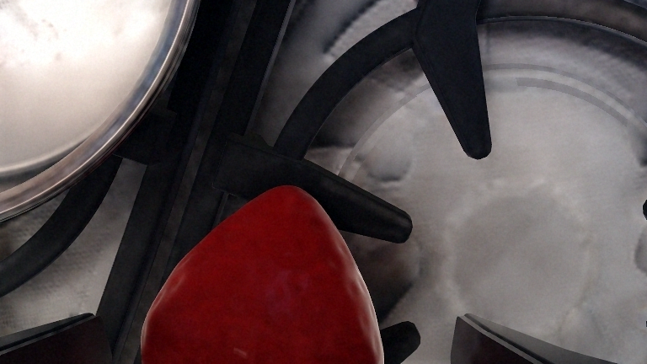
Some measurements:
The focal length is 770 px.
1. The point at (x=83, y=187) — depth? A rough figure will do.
The point at (x=83, y=187) sits about 6 inches away.
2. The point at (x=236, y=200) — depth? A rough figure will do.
The point at (x=236, y=200) sits about 7 inches away.
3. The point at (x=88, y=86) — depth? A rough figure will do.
The point at (x=88, y=86) sits about 6 inches away.
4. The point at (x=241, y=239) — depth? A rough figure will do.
The point at (x=241, y=239) sits about 5 inches away.
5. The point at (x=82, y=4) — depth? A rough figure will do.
The point at (x=82, y=4) sits about 6 inches away.
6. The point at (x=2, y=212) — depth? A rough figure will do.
The point at (x=2, y=212) sits about 5 inches away.
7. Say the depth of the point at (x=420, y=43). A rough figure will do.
Estimated at 6 inches.
